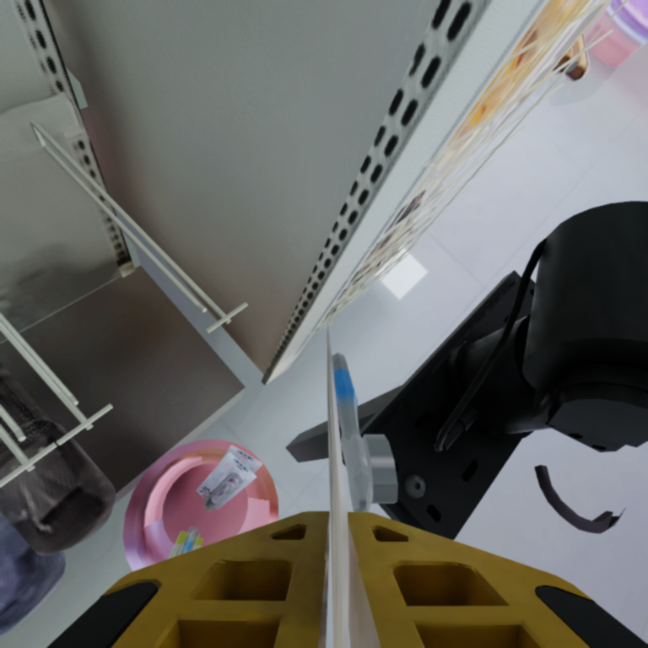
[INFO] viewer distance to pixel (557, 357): 5.8 in.
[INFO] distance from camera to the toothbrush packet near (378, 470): 3.4 in.
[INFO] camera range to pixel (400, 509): 8.7 in.
